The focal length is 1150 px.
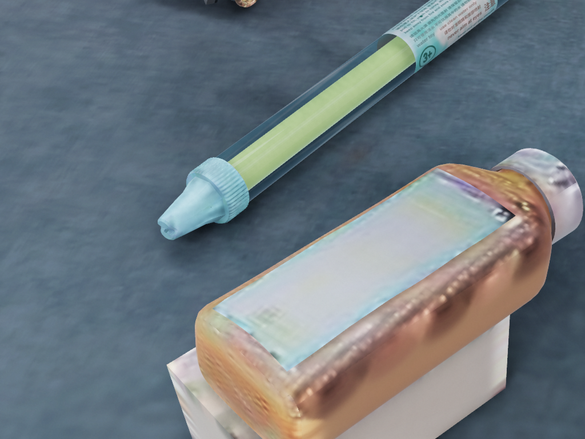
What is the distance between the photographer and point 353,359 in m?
0.388

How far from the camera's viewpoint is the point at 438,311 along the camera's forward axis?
0.405 metres

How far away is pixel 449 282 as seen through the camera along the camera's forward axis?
1.347 ft

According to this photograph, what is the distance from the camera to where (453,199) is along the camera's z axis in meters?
0.439

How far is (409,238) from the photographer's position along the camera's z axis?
42.4 cm

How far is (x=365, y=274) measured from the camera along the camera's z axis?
41.1cm

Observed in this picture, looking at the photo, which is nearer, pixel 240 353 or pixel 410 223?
pixel 240 353

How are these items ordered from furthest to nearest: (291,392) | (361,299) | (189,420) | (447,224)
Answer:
(189,420) → (447,224) → (361,299) → (291,392)

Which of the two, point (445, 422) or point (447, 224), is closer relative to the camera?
point (447, 224)

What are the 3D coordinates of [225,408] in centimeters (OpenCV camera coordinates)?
(-2.4, 6.9, 42.2)

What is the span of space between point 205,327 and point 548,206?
0.144 m

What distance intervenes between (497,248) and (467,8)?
0.917 ft

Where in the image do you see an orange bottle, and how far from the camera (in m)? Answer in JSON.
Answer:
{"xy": [472, 274], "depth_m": 0.414}

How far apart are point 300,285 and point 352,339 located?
0.099 feet

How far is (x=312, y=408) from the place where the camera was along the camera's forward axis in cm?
38.0

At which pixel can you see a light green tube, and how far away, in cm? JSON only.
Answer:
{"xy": [356, 89], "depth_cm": 61.3}

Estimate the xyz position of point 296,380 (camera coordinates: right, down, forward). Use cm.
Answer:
(0.1, 5.3, 38.1)

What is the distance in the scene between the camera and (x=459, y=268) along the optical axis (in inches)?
16.34

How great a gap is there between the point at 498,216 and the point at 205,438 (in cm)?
14.3
